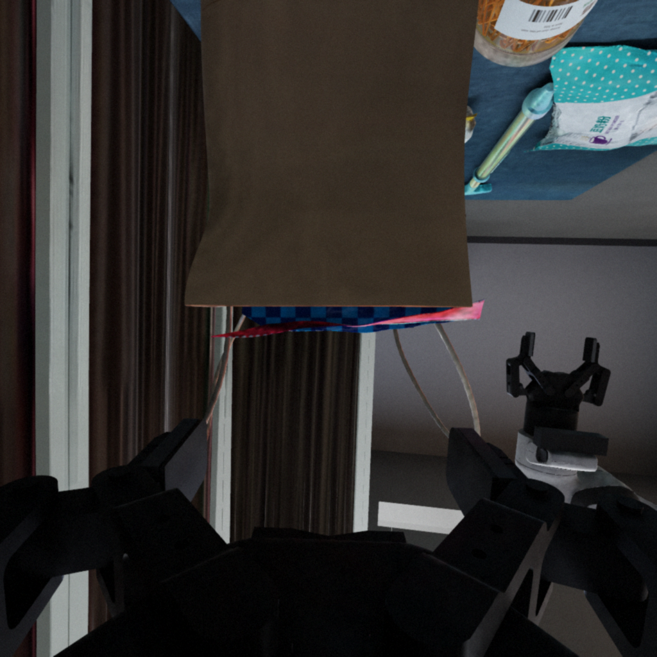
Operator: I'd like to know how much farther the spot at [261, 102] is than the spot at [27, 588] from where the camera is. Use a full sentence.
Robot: The depth gap between the spot at [27, 588] and the farther spot at [261, 102] is 7.0 cm.
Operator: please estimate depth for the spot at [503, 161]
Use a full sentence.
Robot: The camera sees the spot at [503, 161] at a depth of 70.4 cm.
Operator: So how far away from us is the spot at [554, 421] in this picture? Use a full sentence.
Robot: The spot at [554, 421] sits 61.9 cm from the camera.
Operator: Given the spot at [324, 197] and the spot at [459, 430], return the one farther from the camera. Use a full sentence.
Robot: From the camera's viewpoint, the farther of the spot at [324, 197] and the spot at [459, 430] is the spot at [324, 197].
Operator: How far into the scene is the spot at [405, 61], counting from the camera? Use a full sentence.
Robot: The distance between the lens and the spot at [405, 61] is 15.6 cm.
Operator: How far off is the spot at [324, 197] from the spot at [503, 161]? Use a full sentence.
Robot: From the spot at [503, 161] to the spot at [324, 197] it is 66.5 cm.
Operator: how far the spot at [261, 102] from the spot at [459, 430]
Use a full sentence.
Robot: The estimated distance from the spot at [459, 430] to the spot at [261, 102] is 14.2 cm.
